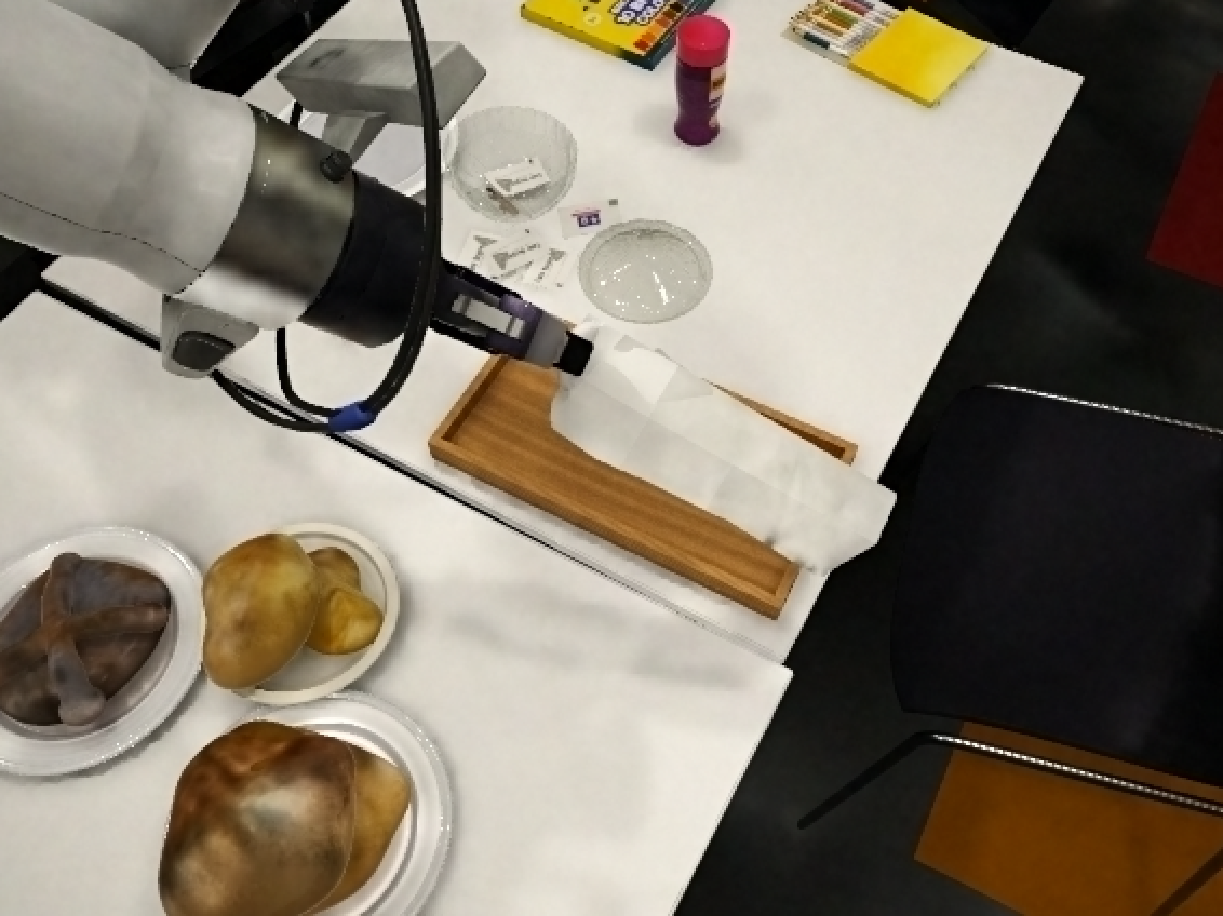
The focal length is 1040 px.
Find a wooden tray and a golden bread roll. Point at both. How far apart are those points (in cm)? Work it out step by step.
Wooden tray: at (703, 575), depth ≈ 79.0 cm
Golden bread roll: at (279, 588), depth ≈ 72.7 cm
Difference across the image ≈ 29.8 cm
Depth difference = 79.0 - 72.7 = 6.3 cm
Distance = √(difference across the image² + depth difference²) = √(29.8² + 6.3²) = 30.5 cm
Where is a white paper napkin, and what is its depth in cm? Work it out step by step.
Position in the image: (778, 478)
Edge pixels: (571, 373), (879, 536)
Size in the image = √((879 - 571)² + (536 - 373)²) = 348 px
Physical size ≈ 22.4 cm
Depth = focal length × physical size / size in the image = 1040 × 22.4 / 348 = 66.9 cm
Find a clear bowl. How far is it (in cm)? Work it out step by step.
Position in the image: (523, 128)
Edge pixels: (445, 165), (576, 165)
Size in the image = 576 - 445 = 131 px
Physical size ≈ 12.5 cm
Depth = focal length × physical size / size in the image = 1040 × 12.5 / 131 = 99.2 cm
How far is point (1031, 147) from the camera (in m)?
1.066
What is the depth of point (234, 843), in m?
0.613
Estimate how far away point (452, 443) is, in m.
0.839
